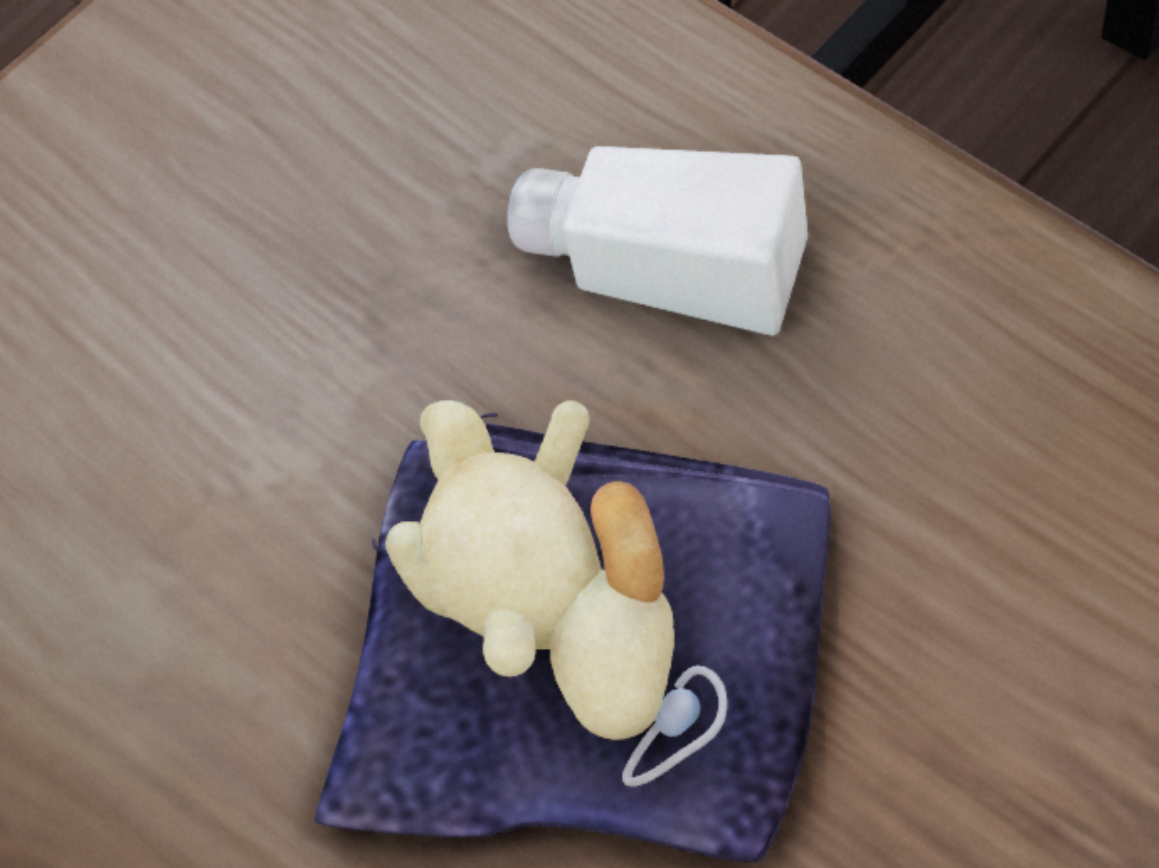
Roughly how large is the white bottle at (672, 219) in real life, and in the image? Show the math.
Physical size ~ 7.6 cm
Edge pixels: (516, 182), (803, 251)
Apparent size = sqrt((803 - 516)**2 + (251 - 182)**2) = 295 px
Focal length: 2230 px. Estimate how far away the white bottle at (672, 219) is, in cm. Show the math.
Depth = focal length * physical size / apparent size = 2230 * 7.6 / 295 = 57.5 cm
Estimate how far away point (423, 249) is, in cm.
60.0
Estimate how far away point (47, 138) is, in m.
0.635
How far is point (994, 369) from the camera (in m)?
0.561
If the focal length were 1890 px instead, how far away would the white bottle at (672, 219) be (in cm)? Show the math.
Depth = focal length * physical size / apparent size = 1890 * 7.6 / 295 = 48.7 cm
